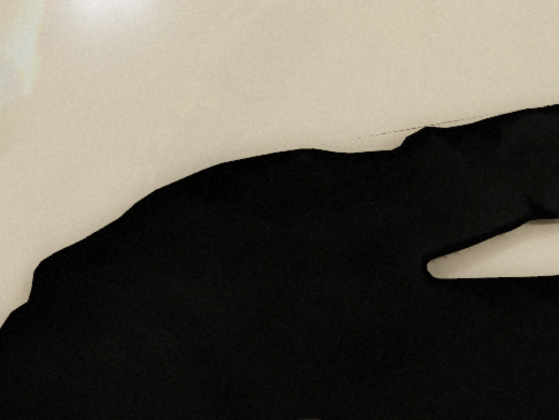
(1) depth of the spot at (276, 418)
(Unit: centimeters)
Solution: Approximately 23.4 centimeters
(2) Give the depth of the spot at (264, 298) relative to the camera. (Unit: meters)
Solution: Approximately 0.248 meters
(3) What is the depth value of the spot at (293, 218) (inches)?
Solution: Approximately 10.2 inches
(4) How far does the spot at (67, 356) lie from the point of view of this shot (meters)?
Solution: Approximately 0.225 meters
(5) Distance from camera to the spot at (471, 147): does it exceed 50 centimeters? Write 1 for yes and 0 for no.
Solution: 0
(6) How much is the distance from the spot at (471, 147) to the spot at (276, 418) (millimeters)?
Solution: Approximately 149 millimeters
